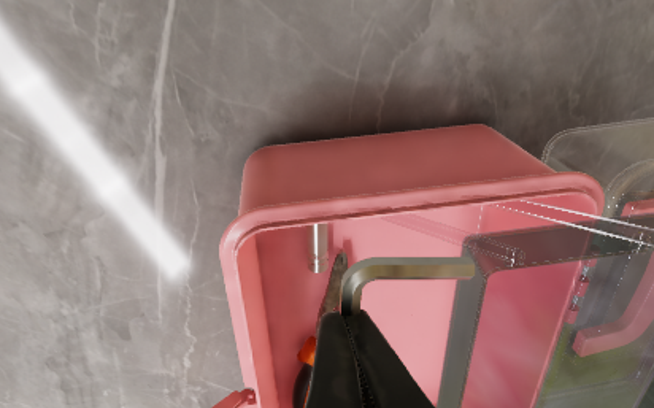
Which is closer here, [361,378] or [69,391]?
[361,378]

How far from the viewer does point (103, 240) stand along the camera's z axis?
0.24 meters

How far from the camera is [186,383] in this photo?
0.32m

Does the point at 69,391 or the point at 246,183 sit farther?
the point at 69,391

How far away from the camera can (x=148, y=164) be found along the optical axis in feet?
0.72

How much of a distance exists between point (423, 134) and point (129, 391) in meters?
0.27

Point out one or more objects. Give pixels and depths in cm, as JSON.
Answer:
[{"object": "metal cylinder", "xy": [315, 253], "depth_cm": 25.0}]

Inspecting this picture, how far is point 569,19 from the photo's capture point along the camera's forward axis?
21.6 cm

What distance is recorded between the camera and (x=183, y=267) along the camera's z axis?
26.0 cm

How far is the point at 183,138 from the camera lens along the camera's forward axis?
215 mm

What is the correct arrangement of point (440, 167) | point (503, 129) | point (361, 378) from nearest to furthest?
point (361, 378)
point (440, 167)
point (503, 129)

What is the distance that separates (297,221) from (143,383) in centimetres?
22.1

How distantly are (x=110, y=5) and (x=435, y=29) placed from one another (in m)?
0.15

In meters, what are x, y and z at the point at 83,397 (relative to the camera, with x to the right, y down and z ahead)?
(-0.172, 0.135, 0.309)

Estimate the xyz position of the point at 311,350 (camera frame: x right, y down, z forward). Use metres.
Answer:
(-0.011, 0.093, 0.293)

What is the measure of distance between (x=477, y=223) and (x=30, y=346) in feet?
0.95

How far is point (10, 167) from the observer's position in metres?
0.21

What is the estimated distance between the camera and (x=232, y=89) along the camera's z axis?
0.20 metres
